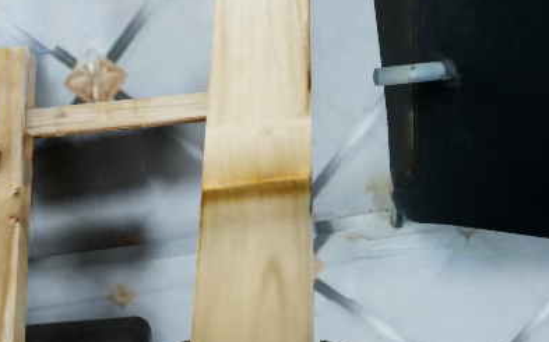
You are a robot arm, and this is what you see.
Please give distance of the grey pipe stub at pixel x=398, y=76 from the point at x=518, y=10. In mm, please.
128 millimeters.
Give me the depth of the grey pipe stub at pixel x=398, y=76. In mm, please.
509 millimeters.
Which of these is closer to the viewer: the point at x=518, y=10 or the point at x=437, y=311?
The point at x=518, y=10.
what is distance of the point at x=361, y=244 to the camera
In mm, please.
661 millimeters.
